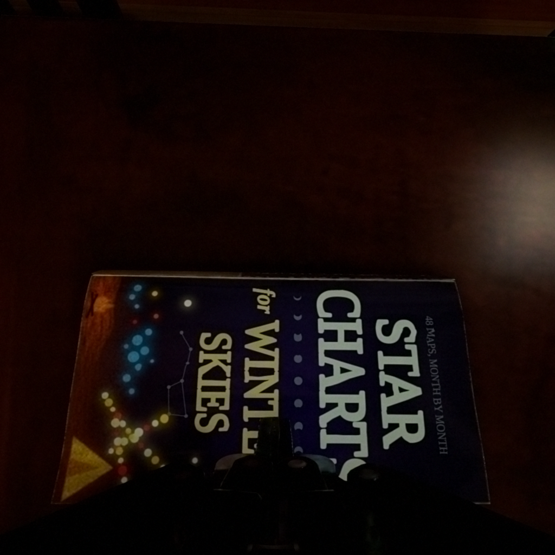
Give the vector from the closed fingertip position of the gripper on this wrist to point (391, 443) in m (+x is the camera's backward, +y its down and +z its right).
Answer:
(-0.042, 0.015, 0.053)

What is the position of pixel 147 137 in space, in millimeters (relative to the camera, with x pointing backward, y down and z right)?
(-271, -84, -78)

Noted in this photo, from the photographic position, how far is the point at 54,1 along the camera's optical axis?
447 mm

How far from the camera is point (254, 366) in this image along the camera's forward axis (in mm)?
218

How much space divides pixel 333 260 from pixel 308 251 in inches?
0.62

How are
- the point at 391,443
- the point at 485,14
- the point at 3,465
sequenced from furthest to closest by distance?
the point at 485,14 > the point at 3,465 > the point at 391,443

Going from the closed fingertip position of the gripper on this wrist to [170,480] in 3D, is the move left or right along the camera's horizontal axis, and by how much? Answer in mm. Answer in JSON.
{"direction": "left", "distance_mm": 26}

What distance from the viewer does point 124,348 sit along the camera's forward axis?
21.9 cm

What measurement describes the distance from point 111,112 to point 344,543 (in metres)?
0.265

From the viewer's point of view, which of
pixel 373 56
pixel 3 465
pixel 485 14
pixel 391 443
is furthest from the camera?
pixel 485 14

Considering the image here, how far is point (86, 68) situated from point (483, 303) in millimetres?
277

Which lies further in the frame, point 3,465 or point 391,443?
point 3,465

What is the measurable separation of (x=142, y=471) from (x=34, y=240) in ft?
0.486

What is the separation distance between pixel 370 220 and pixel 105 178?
0.160 metres

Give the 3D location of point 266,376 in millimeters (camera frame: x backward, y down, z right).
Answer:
(-217, 47, -5)

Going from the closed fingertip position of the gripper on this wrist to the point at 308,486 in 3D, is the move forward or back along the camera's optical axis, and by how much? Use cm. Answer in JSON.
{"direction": "back", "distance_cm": 5.8}

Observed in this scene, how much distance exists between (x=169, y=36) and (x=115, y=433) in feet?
0.756

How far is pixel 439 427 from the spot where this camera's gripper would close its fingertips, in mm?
89

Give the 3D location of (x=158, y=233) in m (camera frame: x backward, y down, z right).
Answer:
(-0.266, -0.026, -0.070)

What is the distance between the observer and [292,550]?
90 millimetres

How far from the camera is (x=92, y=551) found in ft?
0.313

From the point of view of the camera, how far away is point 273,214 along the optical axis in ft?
0.884

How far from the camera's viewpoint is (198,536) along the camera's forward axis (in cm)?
8.4

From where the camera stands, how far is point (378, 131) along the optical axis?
0.907 feet

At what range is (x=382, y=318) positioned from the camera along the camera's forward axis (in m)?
0.228

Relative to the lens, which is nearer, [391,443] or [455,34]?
[391,443]

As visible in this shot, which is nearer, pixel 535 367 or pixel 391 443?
pixel 391 443
